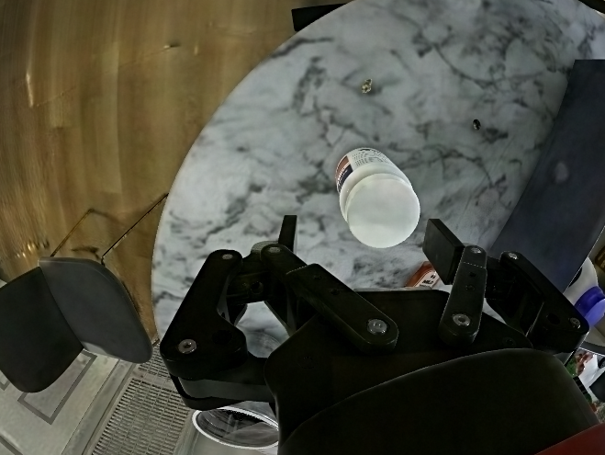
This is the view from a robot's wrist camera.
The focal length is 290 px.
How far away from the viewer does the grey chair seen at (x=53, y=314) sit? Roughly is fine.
about 78 cm

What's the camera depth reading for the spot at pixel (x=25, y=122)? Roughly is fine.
about 97 cm

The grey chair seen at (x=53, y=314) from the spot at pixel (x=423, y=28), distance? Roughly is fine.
about 128 cm

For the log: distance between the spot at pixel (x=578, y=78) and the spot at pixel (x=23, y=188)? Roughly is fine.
about 212 cm

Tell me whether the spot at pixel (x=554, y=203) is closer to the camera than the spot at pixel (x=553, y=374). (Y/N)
N

